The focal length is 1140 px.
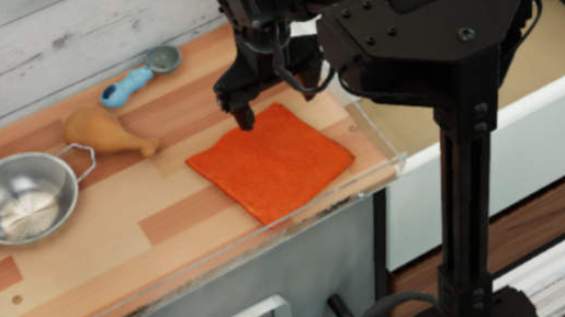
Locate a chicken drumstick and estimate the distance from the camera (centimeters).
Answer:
(110, 138), 102.9 centimeters

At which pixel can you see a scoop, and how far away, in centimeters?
(157, 61), 110.6 centimeters

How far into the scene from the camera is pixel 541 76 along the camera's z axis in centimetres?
119.3

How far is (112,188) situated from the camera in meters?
1.024

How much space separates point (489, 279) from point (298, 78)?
1.045ft

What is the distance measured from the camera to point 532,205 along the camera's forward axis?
1.266 metres

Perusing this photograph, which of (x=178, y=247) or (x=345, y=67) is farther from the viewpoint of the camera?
(x=178, y=247)

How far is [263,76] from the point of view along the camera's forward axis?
907 millimetres

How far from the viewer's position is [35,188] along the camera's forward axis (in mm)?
1027

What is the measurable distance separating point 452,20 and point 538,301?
1.401 ft

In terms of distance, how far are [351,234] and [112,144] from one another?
24.0cm

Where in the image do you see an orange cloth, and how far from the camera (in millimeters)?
(306, 163), 1015 millimeters

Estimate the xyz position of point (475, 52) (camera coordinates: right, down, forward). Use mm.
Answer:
(92, -51, 541)

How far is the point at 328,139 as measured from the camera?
1031 millimetres

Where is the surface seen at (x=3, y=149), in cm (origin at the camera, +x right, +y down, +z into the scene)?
(-26.1, -0.8, 106.0)

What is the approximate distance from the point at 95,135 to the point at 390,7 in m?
0.511

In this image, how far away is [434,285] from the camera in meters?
1.276

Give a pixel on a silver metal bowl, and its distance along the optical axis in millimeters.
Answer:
[22,190], 1027 millimeters

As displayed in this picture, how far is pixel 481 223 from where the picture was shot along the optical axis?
64.5 cm
